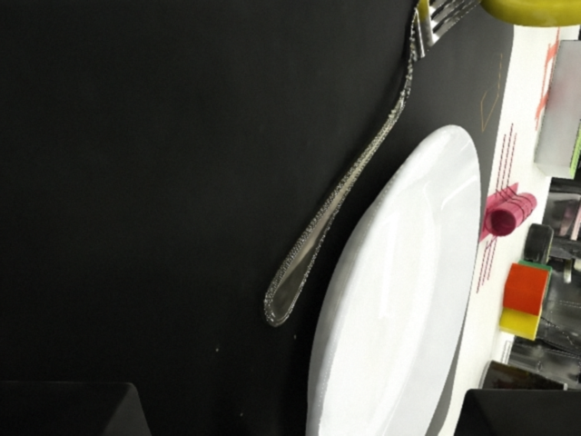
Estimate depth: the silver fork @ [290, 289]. 14.4 cm
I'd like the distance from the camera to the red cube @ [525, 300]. 66.3 cm
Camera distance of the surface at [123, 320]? 9.6 cm
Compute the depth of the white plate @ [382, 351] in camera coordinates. 22.2 cm
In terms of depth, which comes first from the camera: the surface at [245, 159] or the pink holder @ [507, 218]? the surface at [245, 159]
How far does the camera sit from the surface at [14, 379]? 7.9 cm
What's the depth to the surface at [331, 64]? 14.5 cm
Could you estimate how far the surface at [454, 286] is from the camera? 28.5 cm
